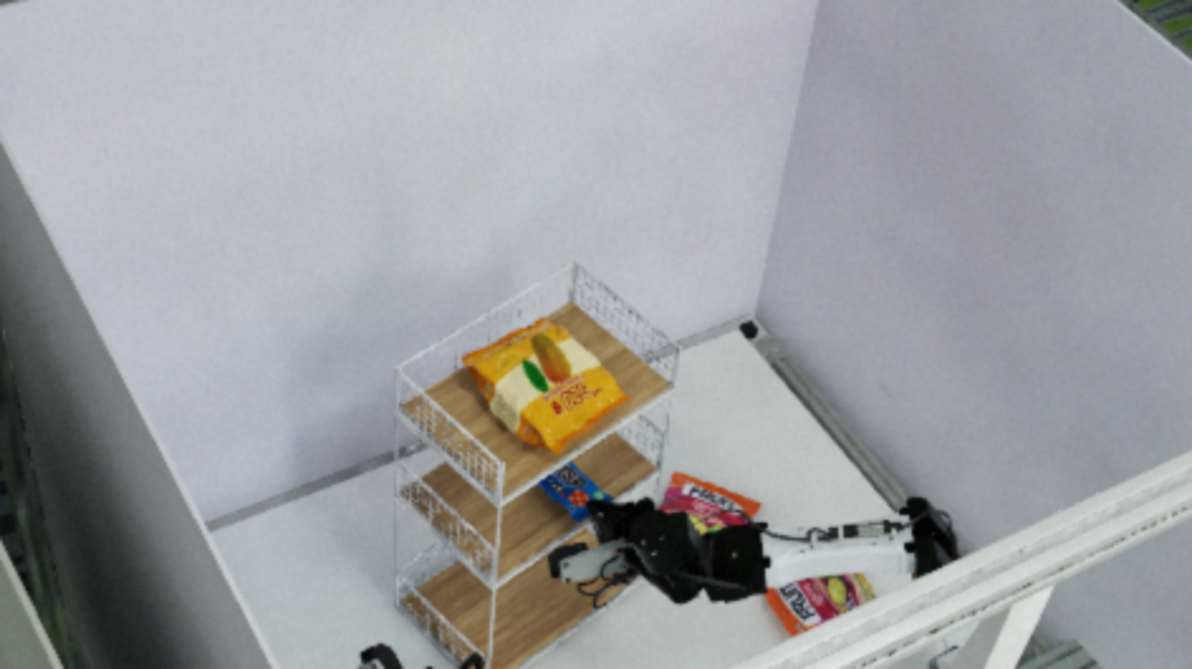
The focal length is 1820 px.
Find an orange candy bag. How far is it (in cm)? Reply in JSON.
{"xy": [541, 374], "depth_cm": 219.4}
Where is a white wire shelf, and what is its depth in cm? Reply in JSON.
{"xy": [493, 576], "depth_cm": 226.1}
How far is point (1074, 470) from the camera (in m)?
2.48
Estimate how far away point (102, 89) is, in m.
1.96
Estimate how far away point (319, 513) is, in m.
2.62
